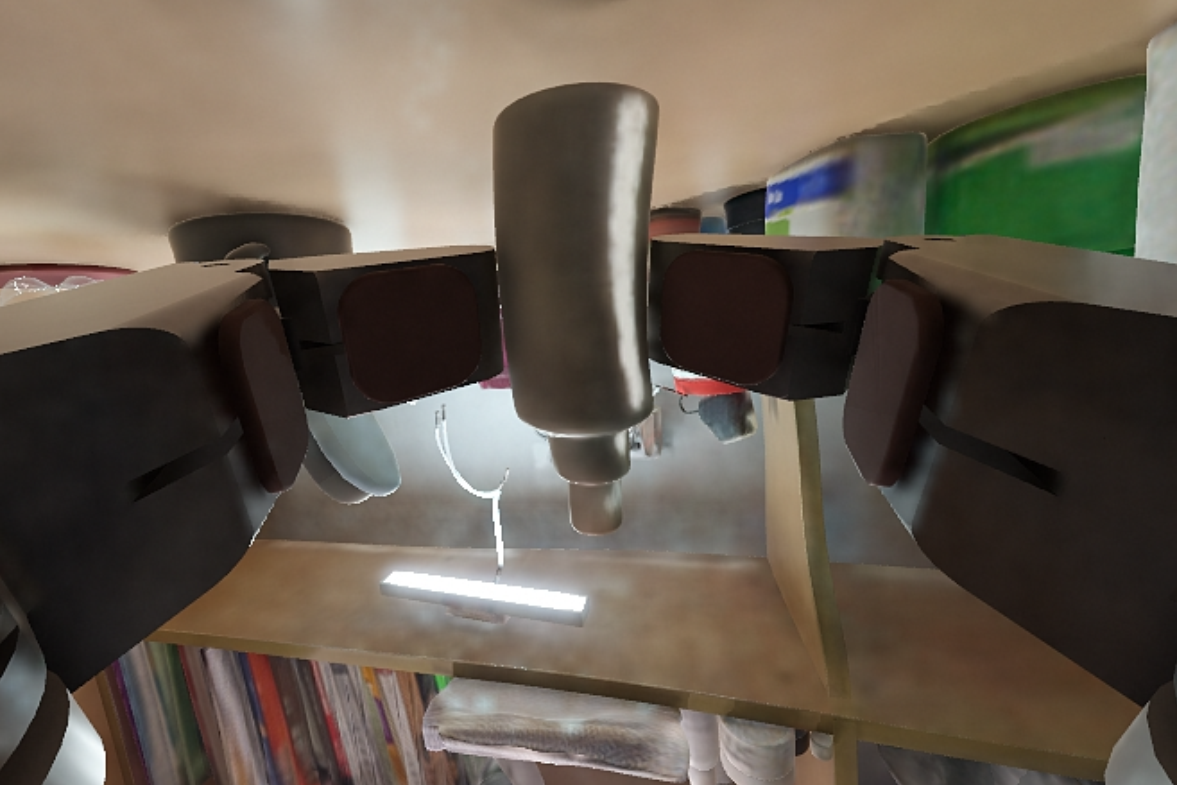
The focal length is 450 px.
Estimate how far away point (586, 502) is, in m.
0.13
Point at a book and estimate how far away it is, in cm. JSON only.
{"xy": [411, 733], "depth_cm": 59.9}
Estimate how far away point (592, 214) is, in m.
0.11
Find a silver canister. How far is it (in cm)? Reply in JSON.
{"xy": [584, 163], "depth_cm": 10.2}
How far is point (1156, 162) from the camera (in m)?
0.15
